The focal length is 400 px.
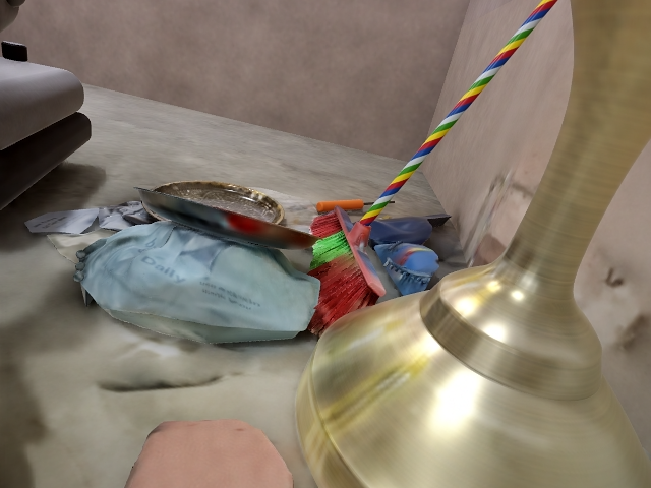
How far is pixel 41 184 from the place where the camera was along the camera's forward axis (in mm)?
772

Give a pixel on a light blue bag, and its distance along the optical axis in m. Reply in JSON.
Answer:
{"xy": [213, 290], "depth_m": 0.453}

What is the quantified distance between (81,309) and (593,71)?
1.830 ft

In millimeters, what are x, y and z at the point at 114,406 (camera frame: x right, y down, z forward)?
(-196, 151, 367)

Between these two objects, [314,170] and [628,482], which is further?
[314,170]

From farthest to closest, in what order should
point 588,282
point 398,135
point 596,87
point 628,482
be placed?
point 398,135 > point 588,282 > point 628,482 > point 596,87

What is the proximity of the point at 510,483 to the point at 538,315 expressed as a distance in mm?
127

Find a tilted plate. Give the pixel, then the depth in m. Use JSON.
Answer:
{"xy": [236, 229], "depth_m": 0.467}

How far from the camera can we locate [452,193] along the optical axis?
121.8 cm

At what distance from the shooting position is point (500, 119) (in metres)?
0.955

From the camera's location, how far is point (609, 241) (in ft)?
1.769

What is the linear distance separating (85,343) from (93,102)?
4.909ft

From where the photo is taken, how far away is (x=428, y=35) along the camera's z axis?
67.36 inches

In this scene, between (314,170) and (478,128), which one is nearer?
(478,128)

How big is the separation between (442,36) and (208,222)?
5.416 feet

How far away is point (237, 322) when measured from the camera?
45.3 centimetres

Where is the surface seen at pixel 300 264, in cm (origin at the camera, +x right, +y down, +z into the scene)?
(-4.4, 3.7, 70.4)

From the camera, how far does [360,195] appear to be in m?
1.197

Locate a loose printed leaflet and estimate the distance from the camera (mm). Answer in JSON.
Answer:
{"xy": [59, 220], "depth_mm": 651}

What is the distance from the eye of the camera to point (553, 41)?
2.373 ft
